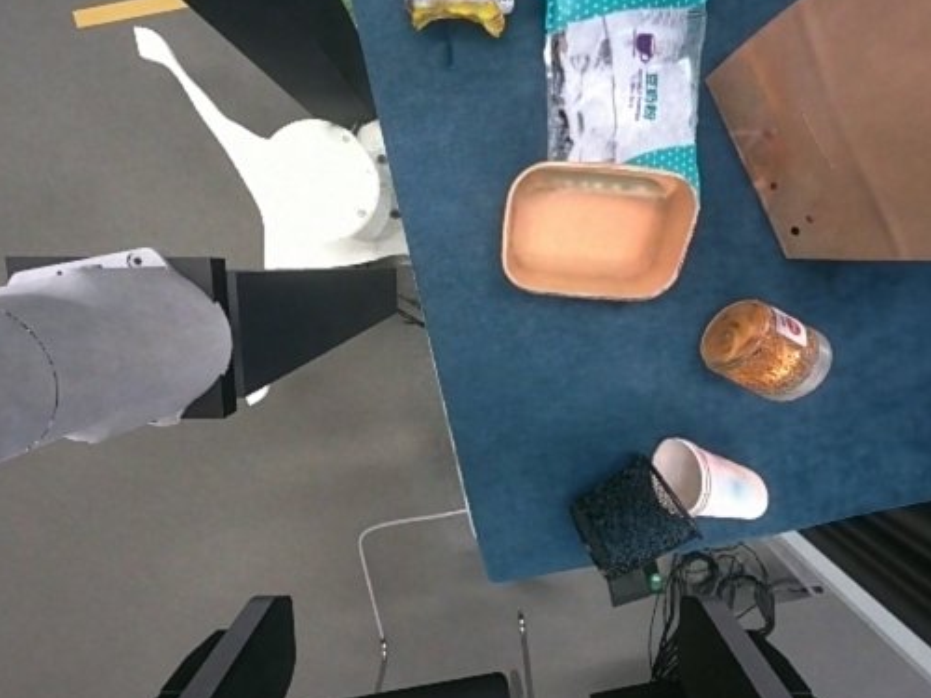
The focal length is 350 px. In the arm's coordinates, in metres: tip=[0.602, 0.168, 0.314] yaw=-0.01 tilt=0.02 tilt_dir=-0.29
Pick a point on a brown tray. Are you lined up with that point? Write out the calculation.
Brown tray: at (622, 209)
Where the gripper would land: (483, 338)
Offset right in the picture ~ 0.135 m
Offset up in the picture ~ 0.133 m
Picture right, in the arm's axes = (cos(yaw), sin(yaw)) = (cos(-0.01), sin(-0.01)) = (1.000, -0.010)
Picture up, in the arm's axes = (-sin(yaw), cos(yaw)) = (0.010, 1.000)
Move = offset right * picture right + offset up * picture up = 0.135 * (1.000, -0.010) + 0.133 * (0.010, 1.000) = (0.136, 0.132) m
New position = tip + move = (0.602, 0.168) + (0.136, 0.132) = (0.738, 0.300) m
Distance to move = sqrt(0.136**2 + 0.132**2) = 0.190 m
Lined up (within 0.02 m)? 0.190 >= 0.02, so no
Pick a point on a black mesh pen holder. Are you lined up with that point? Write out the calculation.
Black mesh pen holder: at (580, 525)
Where the gripper would land: (483, 338)
Offset right in the picture ~ 0.096 m
Offset up in the picture ~ -0.181 m
Picture right, in the arm's axes = (cos(yaw), sin(yaw)) = (cos(-0.01), sin(-0.01)) = (1.000, -0.010)
Picture up, in the arm's axes = (-sin(yaw), cos(yaw)) = (0.010, 1.000)
Move = offset right * picture right + offset up * picture up = 0.096 * (1.000, -0.010) + (-0.181) * (0.010, 1.000) = (0.094, -0.182) m
New position = tip + move = (0.602, 0.168) + (0.094, -0.182) = (0.696, -0.014) m
Distance to move = sqrt(0.094**2 + (-0.182)**2) = 0.205 m
Lined up (within 0.02 m)? 0.205 >= 0.02, so no
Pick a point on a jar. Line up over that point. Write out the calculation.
Jar: at (769, 339)
Where the gripper would land: (483, 338)
Offset right in the picture ~ 0.253 m
Offset up in the picture ~ 0.015 m
Picture right, in the arm's axes = (cos(yaw), sin(yaw)) = (cos(-0.01), sin(-0.01)) = (1.000, -0.010)
Picture up, in the arm's axes = (-sin(yaw), cos(yaw)) = (0.010, 1.000)
Move = offset right * picture right + offset up * picture up = 0.253 * (1.000, -0.010) + 0.015 * (0.010, 1.000) = (0.253, 0.012) m
New position = tip + move = (0.602, 0.168) + (0.253, 0.012) = (0.855, 0.180) m
Distance to move = sqrt(0.253**2 + 0.012**2) = 0.253 m
Lined up already (within 0.02 m)? 0.253 >= 0.02, so no
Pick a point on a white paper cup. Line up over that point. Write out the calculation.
White paper cup: at (736, 483)
Where the gripper would land: (483, 338)
Offset right in the picture ~ 0.252 m
Offset up in the picture ~ -0.137 m
Picture right, in the arm's axes = (cos(yaw), sin(yaw)) = (cos(-0.01), sin(-0.01)) = (1.000, -0.010)
Picture up, in the arm's axes = (-sin(yaw), cos(yaw)) = (0.010, 1.000)
Move = offset right * picture right + offset up * picture up = 0.252 * (1.000, -0.010) + (-0.137) * (0.010, 1.000) = (0.251, -0.140) m
New position = tip + move = (0.602, 0.168) + (0.251, -0.140) = (0.853, 0.028) m
Distance to move = sqrt(0.251**2 + (-0.140)**2) = 0.287 m
Lined up already (within 0.02 m)? 0.287 >= 0.02, so no
